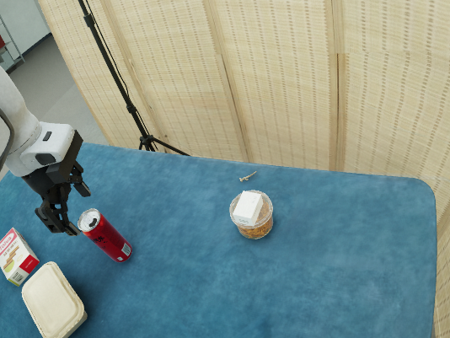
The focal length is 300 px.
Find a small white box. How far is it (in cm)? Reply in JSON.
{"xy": [244, 211], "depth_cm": 54.1}
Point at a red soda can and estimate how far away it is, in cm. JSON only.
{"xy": [95, 232], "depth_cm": 52.7}
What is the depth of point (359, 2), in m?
0.727
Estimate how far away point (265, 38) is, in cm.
105.4
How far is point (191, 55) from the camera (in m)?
1.310
